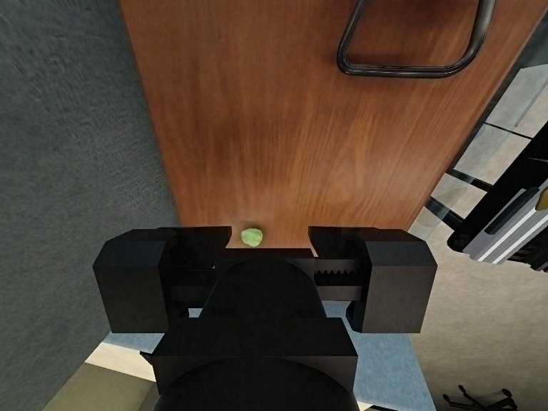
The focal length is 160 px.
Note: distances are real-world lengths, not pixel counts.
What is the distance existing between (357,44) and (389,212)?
208 mm

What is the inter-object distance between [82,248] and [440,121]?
1.379 ft

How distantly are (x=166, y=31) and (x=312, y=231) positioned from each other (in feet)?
0.882

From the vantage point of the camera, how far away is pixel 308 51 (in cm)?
17.0

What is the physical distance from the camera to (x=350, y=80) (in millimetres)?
176

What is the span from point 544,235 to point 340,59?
403 millimetres

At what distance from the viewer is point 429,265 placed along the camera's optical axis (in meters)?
0.083

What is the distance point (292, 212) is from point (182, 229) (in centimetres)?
18.6

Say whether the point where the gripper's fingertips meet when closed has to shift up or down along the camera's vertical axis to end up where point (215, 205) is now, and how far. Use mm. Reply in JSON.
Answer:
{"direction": "up", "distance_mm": 26}

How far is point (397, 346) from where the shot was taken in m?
0.288

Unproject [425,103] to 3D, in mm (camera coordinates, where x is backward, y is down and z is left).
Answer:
(-176, -109, -162)

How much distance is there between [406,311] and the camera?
0.090 meters

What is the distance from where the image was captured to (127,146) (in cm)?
21.3

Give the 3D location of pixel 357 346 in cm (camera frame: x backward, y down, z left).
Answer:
(-28.7, 24.7, -14.5)

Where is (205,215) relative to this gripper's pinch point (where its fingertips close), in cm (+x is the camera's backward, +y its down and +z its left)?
(-12.0, -0.8, 12.3)

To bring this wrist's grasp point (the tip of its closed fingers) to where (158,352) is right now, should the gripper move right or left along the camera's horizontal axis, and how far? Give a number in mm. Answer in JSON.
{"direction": "left", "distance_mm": 23}

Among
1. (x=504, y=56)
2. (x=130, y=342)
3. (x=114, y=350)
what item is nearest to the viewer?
(x=504, y=56)

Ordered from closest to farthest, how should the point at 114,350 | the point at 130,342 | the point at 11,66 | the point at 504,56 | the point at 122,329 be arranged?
the point at 122,329
the point at 11,66
the point at 504,56
the point at 130,342
the point at 114,350

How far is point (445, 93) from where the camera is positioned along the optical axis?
0.169m

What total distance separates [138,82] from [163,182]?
13.9 centimetres

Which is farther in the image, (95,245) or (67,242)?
(95,245)

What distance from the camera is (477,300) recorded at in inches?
46.36

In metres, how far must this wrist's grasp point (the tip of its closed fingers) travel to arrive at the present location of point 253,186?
0.097

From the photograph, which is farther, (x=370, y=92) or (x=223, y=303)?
(x=370, y=92)

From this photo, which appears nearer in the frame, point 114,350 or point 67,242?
point 67,242

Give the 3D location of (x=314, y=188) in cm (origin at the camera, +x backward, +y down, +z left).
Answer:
(-24.5, -2.5, -6.0)

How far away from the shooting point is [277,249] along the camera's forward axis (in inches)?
3.39
